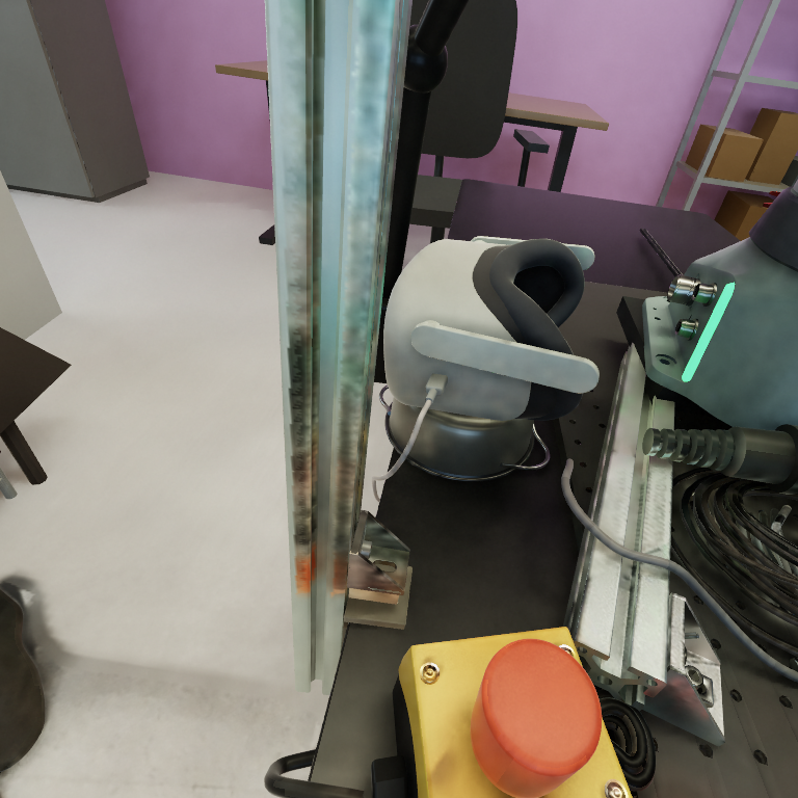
[INFO] Euclidean distance the headset at <463, 303> to the grey cable at <617, 547>: 157 millimetres
[INFO] required jaw opening for the headset at <463, 303>: 101 millimetres
[INFO] the grey cable at <617, 547> z-depth: 238 millimetres
[INFO] viewer distance to the headset at <463, 303>: 274 millimetres
